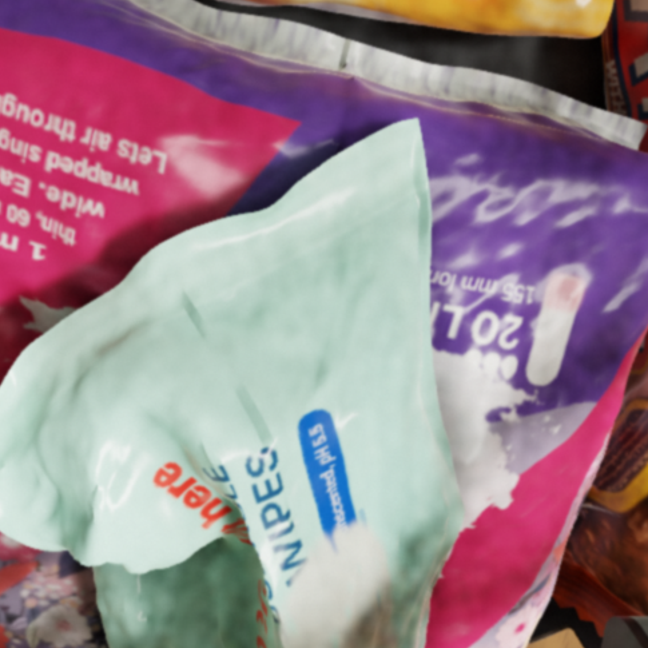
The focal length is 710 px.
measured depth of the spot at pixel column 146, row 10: 11.3 cm
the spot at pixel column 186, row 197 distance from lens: 10.2 cm
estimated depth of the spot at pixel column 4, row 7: 9.7 cm
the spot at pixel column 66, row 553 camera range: 11.7 cm
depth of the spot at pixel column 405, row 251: 9.9 cm
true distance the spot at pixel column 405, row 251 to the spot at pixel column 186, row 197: 3.2 cm
